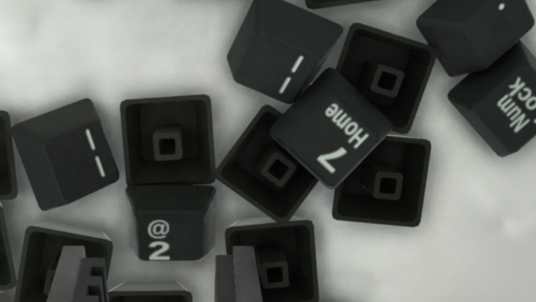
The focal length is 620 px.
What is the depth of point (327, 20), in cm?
12.0
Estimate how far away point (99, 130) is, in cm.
12.6
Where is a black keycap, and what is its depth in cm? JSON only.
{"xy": [183, 211], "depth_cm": 12.1}
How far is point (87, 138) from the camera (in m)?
0.125
